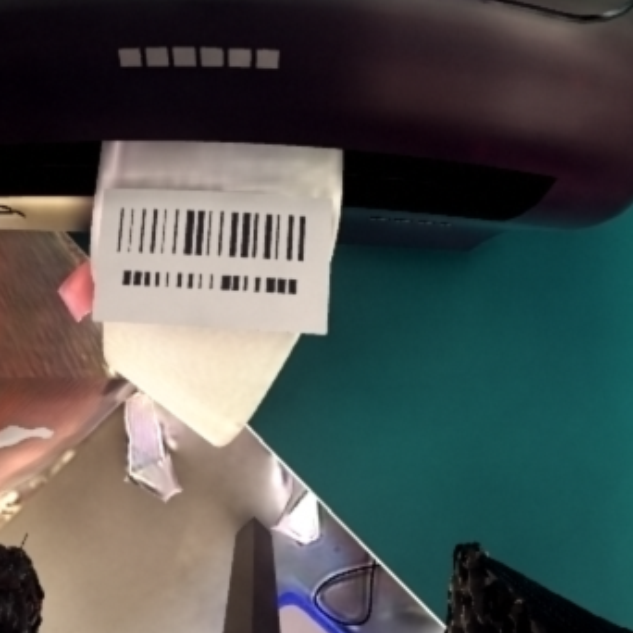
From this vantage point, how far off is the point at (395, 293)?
roughly 24.0 centimetres

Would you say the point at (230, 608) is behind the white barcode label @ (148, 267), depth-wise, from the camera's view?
yes

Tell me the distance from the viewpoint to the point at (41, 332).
roughly 56.7 centimetres

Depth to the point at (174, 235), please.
roughly 13.7 centimetres

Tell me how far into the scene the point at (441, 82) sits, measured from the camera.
roughly 10.4 centimetres

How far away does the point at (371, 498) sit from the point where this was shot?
roughly 23.1 centimetres

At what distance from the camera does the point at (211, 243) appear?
roughly 13.8 centimetres

